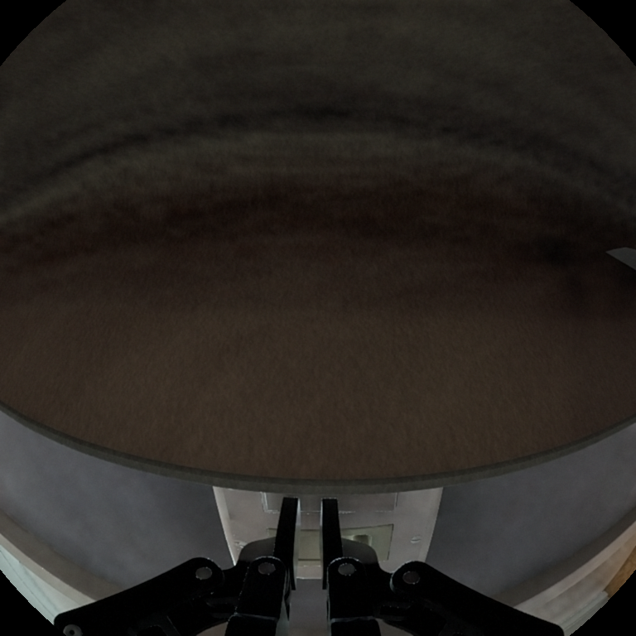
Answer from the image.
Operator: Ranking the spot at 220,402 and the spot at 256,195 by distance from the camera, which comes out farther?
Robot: The spot at 256,195 sits farther back.
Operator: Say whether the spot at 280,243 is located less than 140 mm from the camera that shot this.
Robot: Yes.
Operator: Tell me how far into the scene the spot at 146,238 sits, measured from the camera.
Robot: Roughly 112 mm from the viewpoint.
